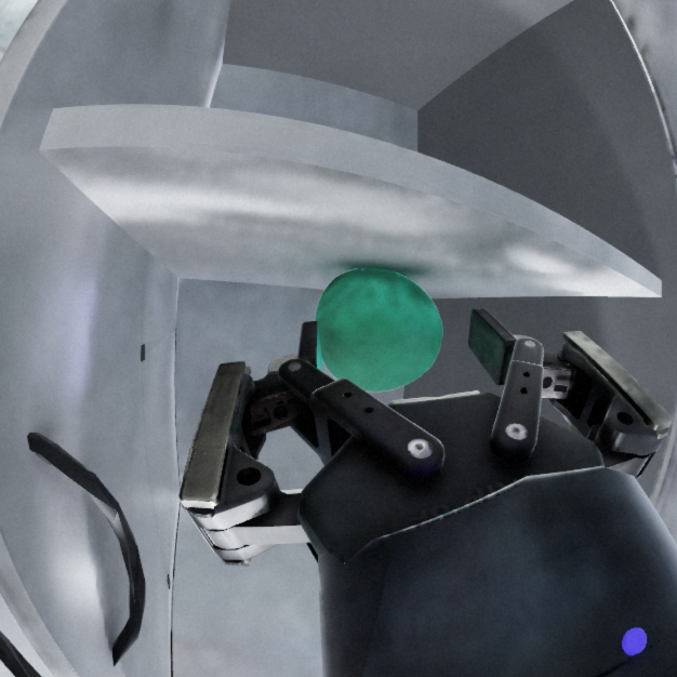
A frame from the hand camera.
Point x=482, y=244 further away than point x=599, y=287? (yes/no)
No
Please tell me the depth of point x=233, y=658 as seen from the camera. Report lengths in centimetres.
11.9 cm
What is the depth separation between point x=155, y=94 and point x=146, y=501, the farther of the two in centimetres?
4.6 cm
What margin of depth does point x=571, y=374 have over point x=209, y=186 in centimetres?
4.6 cm
